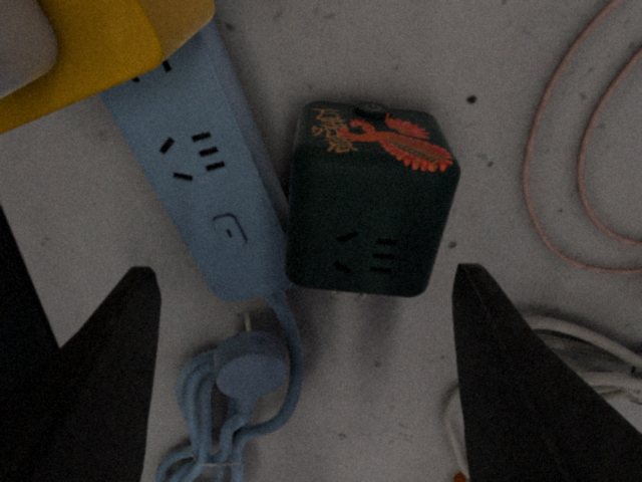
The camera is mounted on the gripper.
Give the depth of the surface at (534, 188) relative to the camera.
=> 0.219 meters
How far does the surface at (627, 228) lie from the point of view of this shot?
=> 0.230 meters
Checking: how far is the dark green plug adapter at (374, 198) from my camera right now?
=> 0.158 meters
Give me the difference in range between the surface at (545, 281) and the surface at (619, 456), the first being farther.
=> 0.174 meters
The surface at (488, 136) is how far from the camera?
=> 0.205 meters
how far is the surface at (24, 481) from the dark green plug adapter at (374, 198) in real life
=> 0.118 meters
How far is the surface at (222, 111) from where the picture was taken?
=> 0.173 meters
